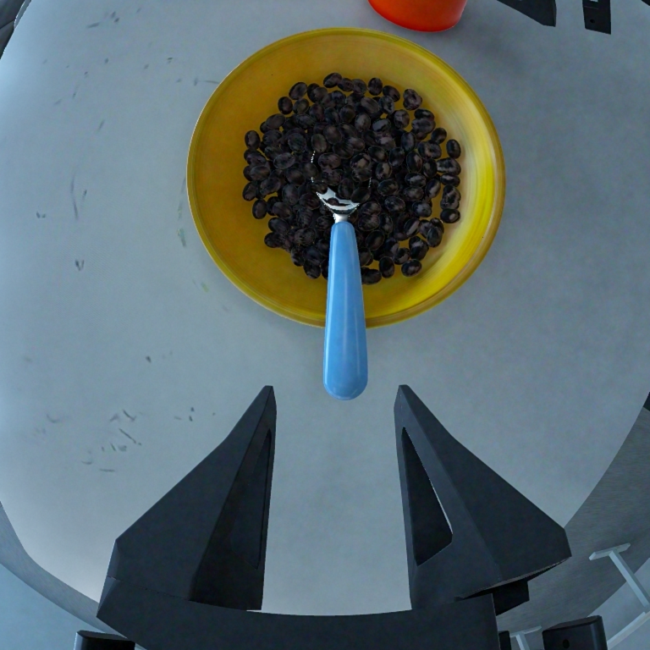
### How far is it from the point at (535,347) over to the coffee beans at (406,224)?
13.8 centimeters

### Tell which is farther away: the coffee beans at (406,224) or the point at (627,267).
The point at (627,267)

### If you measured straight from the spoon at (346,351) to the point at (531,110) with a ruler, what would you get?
21.2 centimeters

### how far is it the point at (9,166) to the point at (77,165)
10.4 centimeters

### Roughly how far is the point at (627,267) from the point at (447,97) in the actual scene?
21.0 centimeters

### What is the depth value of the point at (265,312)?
19.8 centimeters

